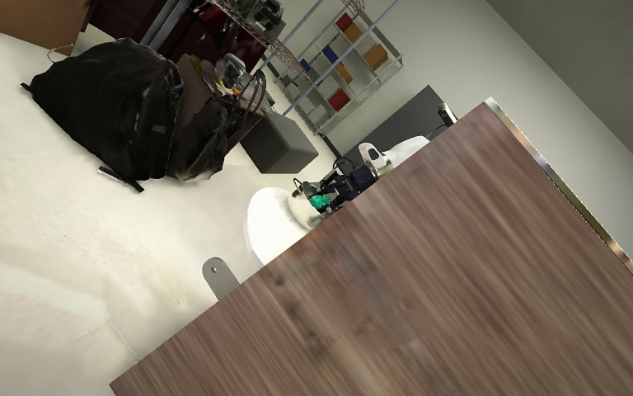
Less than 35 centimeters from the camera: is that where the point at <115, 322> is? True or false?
false
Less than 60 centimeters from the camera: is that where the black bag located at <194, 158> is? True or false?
false
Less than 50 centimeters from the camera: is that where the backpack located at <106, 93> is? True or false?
false
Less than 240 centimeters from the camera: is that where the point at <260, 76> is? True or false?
true
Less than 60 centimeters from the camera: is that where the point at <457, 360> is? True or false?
true
